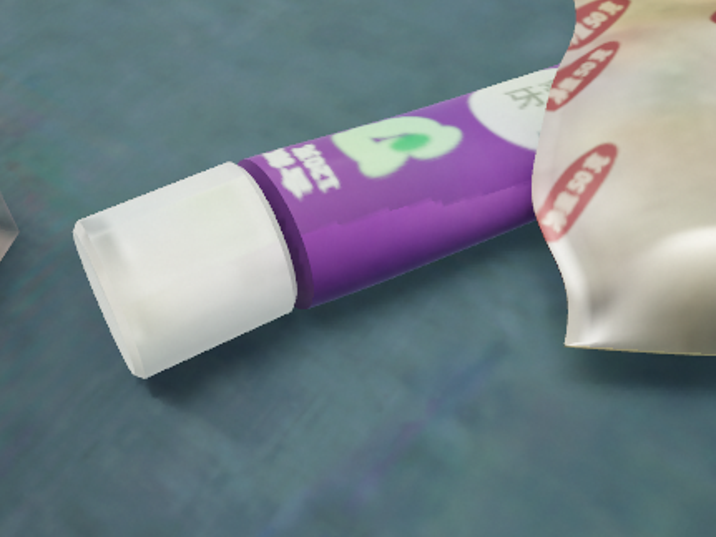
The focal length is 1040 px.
(1) Where along the depth axis is point (220, 313), counting from the camera? Say it as you would aloud.
Solution: Nineteen centimetres.
(2) dist point (701, 158) to point (263, 316)? Say it as you would aloud.
Solution: Nine centimetres.
(3) How far away from the viewer does point (263, 316) sit? Say it as you would aloud.
Solution: Twenty centimetres.
(4) How far would I have to move to get from point (465, 182) to point (203, 233) in a straight line? Say it as you would aloud.
Solution: Five centimetres.
(5) Point (632, 100) — depth? Say it as you would aloud.
Solution: Twenty centimetres.
(6) From the camera, how far is point (465, 182)? Say it as you would aloud.
Solution: Twenty-one centimetres.
(7) depth of point (701, 158)
Say it as you would aloud.
Solution: Nineteen centimetres.
